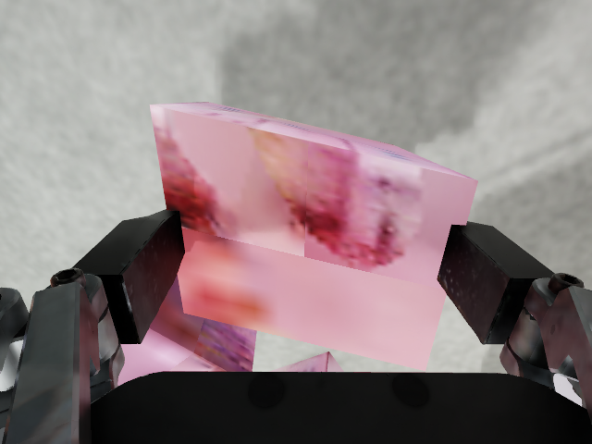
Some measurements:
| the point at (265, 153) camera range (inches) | 4 |
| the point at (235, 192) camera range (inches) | 4 |
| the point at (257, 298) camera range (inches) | 4 |
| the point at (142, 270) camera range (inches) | 3 |
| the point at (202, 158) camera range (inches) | 4 |
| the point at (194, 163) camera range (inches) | 4 |
